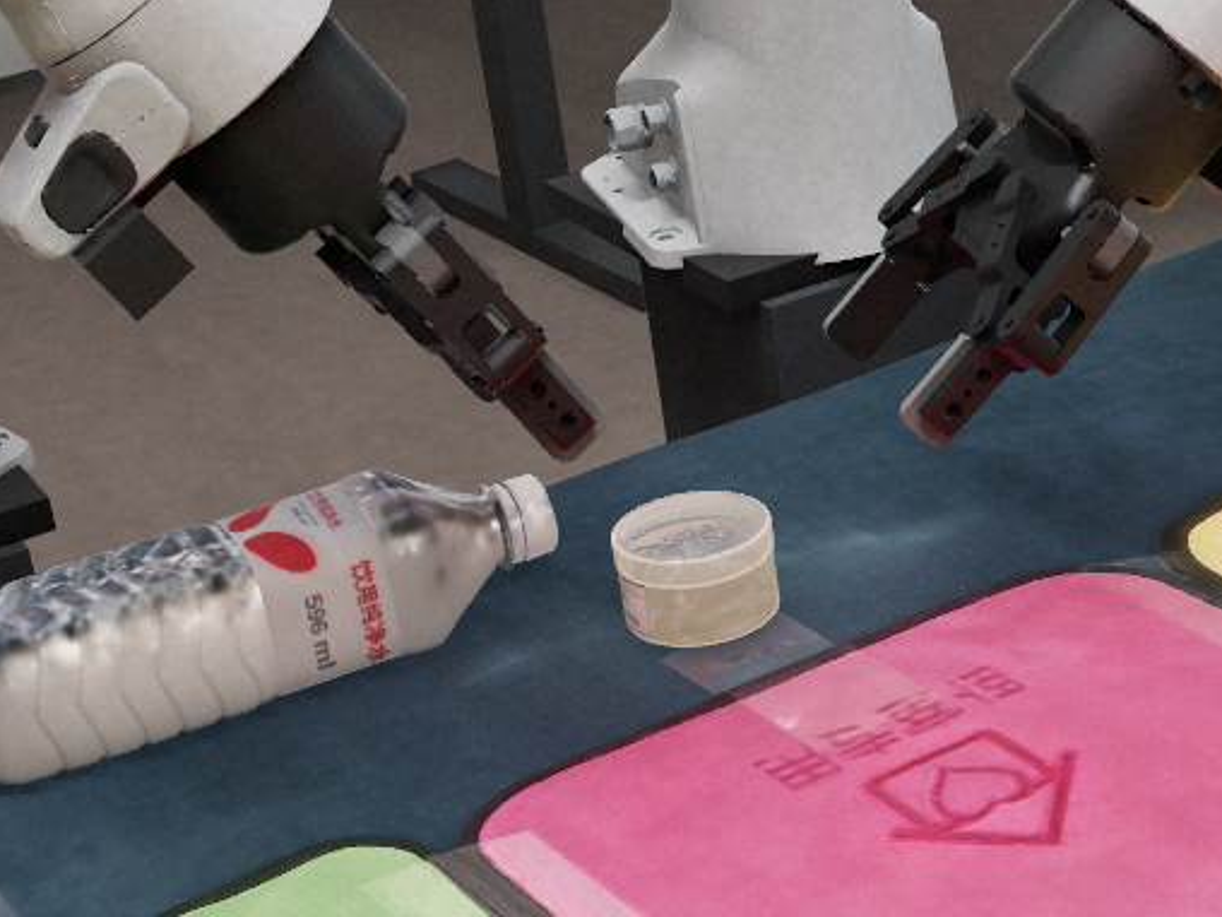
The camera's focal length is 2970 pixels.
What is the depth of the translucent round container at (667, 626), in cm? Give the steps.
Real size ≈ 5.7 cm
Opposite edges: (625, 612), (779, 593)
Size in pixels = √((779 − 625)² + (612 − 593)²) = 155 px
Distance from the camera = focal length × real size ÷ size in pixels = 2970 × 5.7 ÷ 155 = 109.2 cm
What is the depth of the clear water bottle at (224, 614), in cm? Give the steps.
Real size ≈ 7.1 cm
Opposite edges: (197, 525), (254, 707)
Size in pixels = √((254 − 197)² + (707 − 525)²) = 191 px
Distance from the camera = focal length × real size ÷ size in pixels = 2970 × 7.1 ÷ 191 = 110.4 cm
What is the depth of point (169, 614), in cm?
105.2
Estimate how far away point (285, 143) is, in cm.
94.9
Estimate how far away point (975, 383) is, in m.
1.037
